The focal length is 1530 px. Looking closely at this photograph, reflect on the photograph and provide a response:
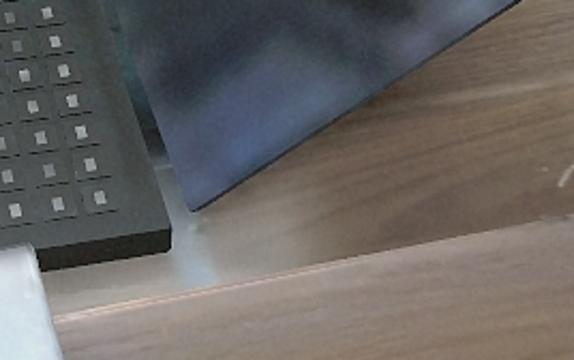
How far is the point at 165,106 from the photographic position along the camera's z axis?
708mm

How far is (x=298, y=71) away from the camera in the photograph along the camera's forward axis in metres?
0.670

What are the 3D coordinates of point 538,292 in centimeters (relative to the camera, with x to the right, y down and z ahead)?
(9.8, 4.4, 60.2)

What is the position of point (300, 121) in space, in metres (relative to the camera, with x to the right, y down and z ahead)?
(0.006, -0.025, 0.659)

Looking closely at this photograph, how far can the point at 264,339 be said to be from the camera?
1.888 feet

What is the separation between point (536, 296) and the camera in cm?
60.1

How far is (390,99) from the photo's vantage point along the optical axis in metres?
0.755

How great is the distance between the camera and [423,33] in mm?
639

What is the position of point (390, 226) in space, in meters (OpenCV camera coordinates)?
(0.048, 0.021, 0.706)

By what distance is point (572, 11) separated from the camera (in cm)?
80.7

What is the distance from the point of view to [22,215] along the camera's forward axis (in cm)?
66.4

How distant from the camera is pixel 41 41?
0.729 m
